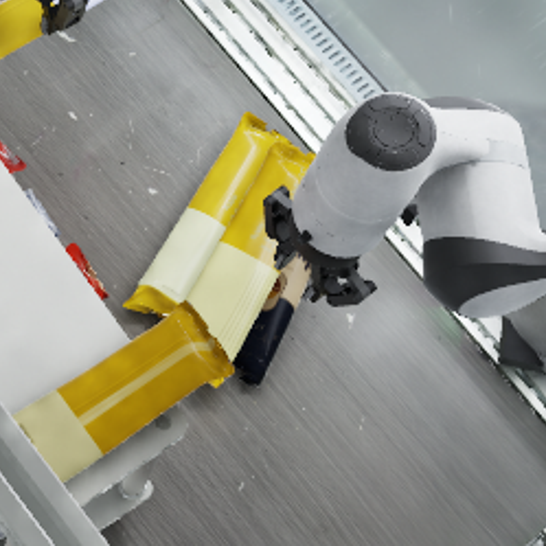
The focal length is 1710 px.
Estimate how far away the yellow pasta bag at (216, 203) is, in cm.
211.1
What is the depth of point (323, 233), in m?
1.485
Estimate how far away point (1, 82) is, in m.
2.111
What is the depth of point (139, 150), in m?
2.087
